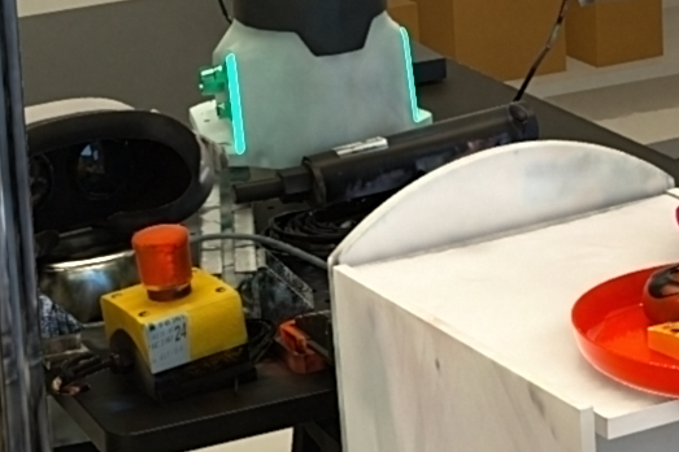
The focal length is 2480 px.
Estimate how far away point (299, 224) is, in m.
1.856
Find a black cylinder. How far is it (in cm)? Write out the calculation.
Location: (440, 142)
Edges: (233, 203), (537, 121)
Size in pixels = √((537 - 233)² + (203 - 121)²) = 315 px
Physical size ≈ 24.6 cm
Distance = focal length · physical size / size in pixels = 2480 · 24.6 / 315 = 193.7 cm
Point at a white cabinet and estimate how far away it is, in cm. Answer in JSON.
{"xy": [419, 208], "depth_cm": 154.5}
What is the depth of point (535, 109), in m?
2.247
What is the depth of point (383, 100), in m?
1.913
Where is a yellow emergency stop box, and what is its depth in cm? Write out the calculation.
Location: (204, 317)
Edges: (151, 227), (189, 397)
Size in pixels = √((189 - 151)² + (397 - 227)²) = 174 px
Physical size ≈ 11.5 cm
Distance = focal length · physical size / size in pixels = 2480 · 11.5 / 174 = 163.9 cm
